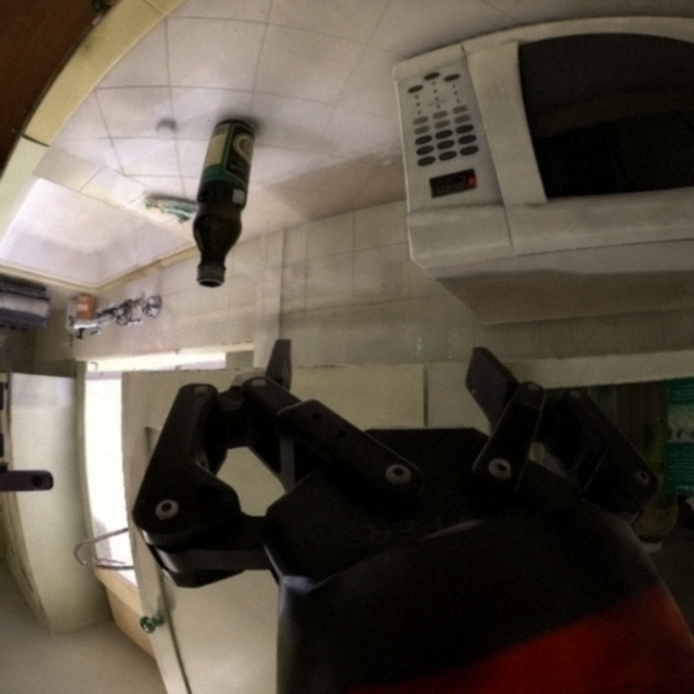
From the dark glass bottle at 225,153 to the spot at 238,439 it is 40.2 centimetres.
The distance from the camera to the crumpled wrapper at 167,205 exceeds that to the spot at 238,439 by 46.8 centimetres.
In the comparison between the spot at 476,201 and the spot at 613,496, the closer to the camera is the spot at 613,496.
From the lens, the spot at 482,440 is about 9.4 centimetres away.
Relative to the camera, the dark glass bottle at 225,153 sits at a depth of 37.7 centimetres.
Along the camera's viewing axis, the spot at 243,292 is 78.3 centimetres out.
